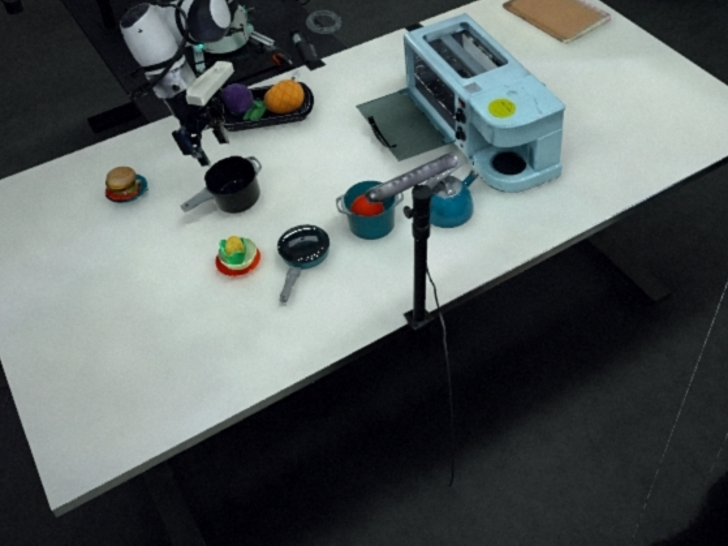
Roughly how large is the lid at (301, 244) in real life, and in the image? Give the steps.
True span ≈ 11.3 cm
Edges: (277, 244), (329, 244)
Apparent span = 329 - 277 = 52 px
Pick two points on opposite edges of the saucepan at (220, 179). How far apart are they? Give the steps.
True span ≈ 11.8 cm
Edges: (220, 209), (221, 159)
Apparent span = √((221 - 220)² + (209 - 159)²) = 50 px
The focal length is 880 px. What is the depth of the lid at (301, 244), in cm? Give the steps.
Distance = focal length · true span / apparent span = 880 · 11.3 / 52 = 191.2 cm
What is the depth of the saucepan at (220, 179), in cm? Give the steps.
Distance = focal length · true span / apparent span = 880 · 11.8 / 50 = 207.7 cm
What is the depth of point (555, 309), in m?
2.76
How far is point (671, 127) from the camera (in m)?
2.22
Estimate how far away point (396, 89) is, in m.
2.36
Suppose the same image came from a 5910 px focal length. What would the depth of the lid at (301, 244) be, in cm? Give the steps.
Distance = focal length · true span / apparent span = 5910 · 11.3 / 52 = 1284.3 cm
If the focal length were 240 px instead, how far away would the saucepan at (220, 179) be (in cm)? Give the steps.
Distance = focal length · true span / apparent span = 240 · 11.8 / 50 = 56.6 cm
